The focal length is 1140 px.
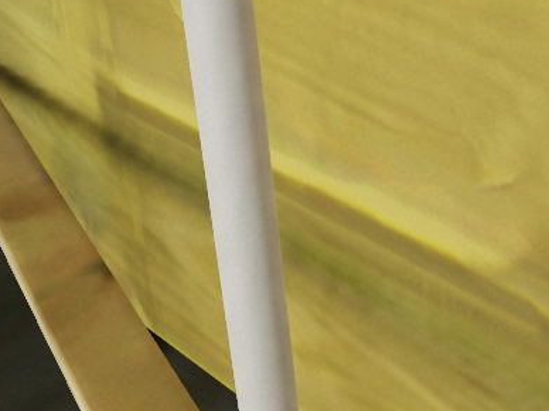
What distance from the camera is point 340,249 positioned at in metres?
0.398

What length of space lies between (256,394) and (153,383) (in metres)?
0.149

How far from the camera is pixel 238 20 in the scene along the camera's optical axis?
169 mm

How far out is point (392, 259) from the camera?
14.72 inches

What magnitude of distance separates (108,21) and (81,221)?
14.1 centimetres

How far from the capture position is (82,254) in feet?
1.362

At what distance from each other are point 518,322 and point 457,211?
1.48 inches

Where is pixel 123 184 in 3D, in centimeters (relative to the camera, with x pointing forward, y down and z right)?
(52.6, -1.0, -6.8)

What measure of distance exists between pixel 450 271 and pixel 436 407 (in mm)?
60

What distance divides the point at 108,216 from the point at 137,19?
5.17 inches

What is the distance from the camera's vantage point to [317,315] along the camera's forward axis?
0.428m

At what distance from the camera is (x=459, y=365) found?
0.366 meters

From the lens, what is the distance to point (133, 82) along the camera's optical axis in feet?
1.569

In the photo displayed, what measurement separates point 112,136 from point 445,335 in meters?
0.209

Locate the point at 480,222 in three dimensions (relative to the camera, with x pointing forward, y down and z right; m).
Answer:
(0.330, 0.005, 0.060)

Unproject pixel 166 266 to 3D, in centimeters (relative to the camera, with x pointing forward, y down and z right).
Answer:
(52.3, 2.7, -4.9)

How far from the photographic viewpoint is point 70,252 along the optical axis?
41.8cm

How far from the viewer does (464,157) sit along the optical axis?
32.4 centimetres
